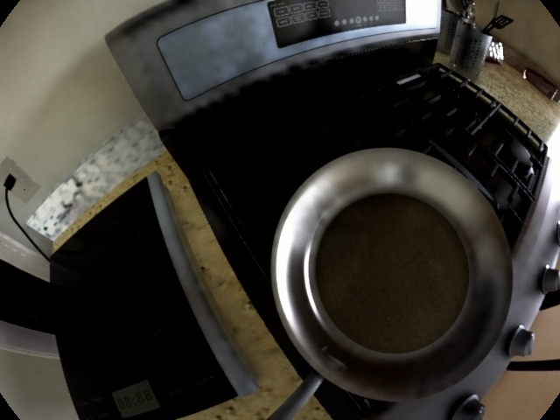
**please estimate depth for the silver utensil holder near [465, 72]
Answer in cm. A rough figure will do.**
47

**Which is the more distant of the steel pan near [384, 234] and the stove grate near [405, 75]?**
stove grate

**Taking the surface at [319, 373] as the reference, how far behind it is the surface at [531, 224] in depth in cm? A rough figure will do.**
8

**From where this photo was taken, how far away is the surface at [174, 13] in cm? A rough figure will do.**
18

